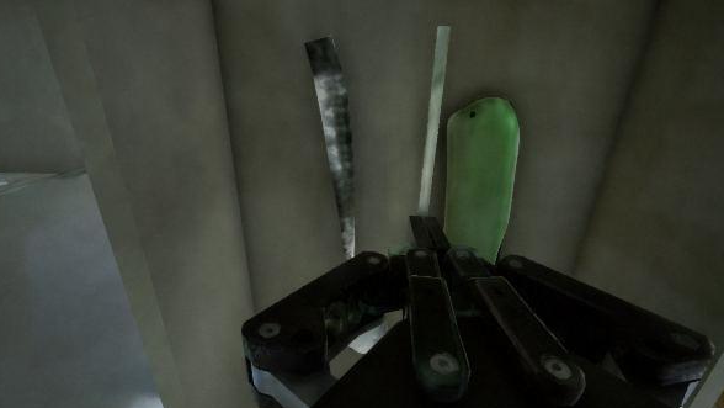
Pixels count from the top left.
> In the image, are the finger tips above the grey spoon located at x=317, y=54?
No.
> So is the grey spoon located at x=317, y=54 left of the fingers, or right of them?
Left, as far as I can tell.
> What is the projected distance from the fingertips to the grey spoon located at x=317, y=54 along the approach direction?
About 1.6 cm along the axis.
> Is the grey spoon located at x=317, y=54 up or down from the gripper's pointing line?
It's up in the gripper's frame.
